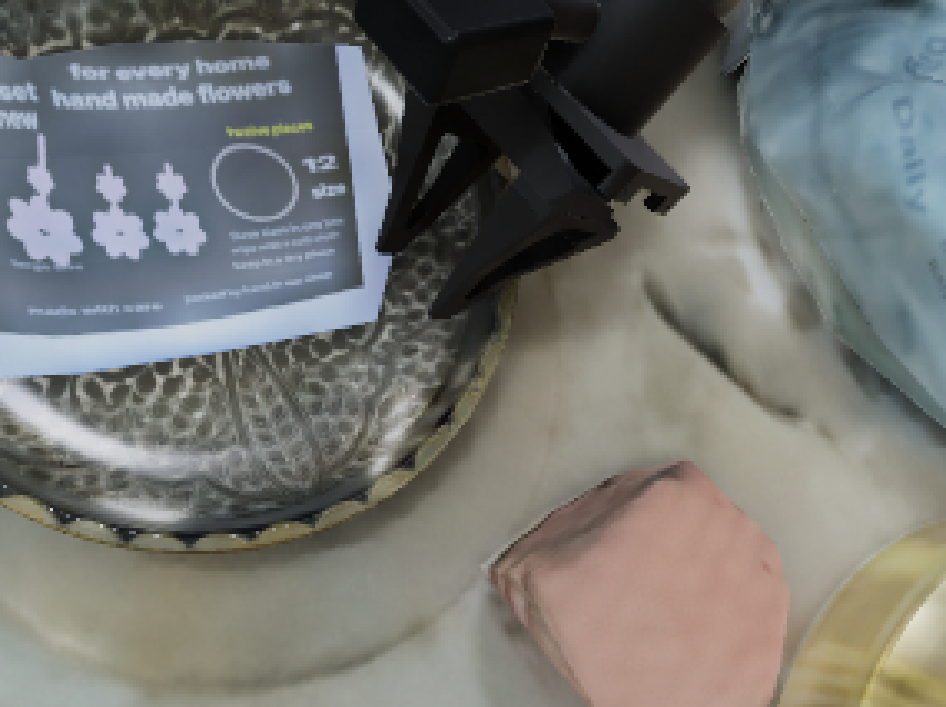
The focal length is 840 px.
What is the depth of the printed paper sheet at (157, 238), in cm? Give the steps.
True size ≈ 14.2 cm
Endpoints: (157, 43), (157, 360)
Size in pixels = 360 - 43 = 317 px
Distance from the camera = focal length * true size / size in pixels = 840 * 14.2 / 317 = 37.6 cm
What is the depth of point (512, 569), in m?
0.369
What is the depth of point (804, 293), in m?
0.472
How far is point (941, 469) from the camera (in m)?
0.477
